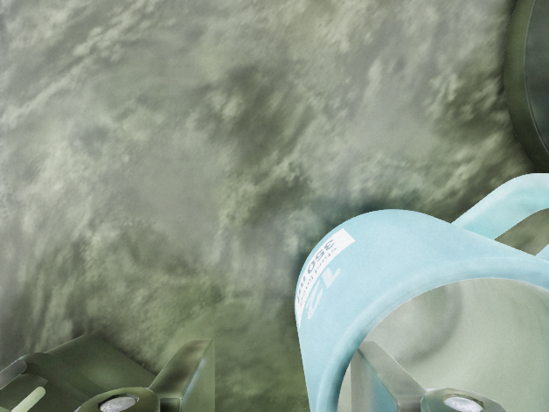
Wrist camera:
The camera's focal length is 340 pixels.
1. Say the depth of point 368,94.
15.6 centimeters
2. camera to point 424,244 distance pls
9.2 centimeters
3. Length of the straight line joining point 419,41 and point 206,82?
9.9 centimeters
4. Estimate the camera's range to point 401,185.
16.1 centimeters
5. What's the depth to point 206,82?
15.7 centimeters
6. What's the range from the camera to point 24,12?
15.5 centimeters
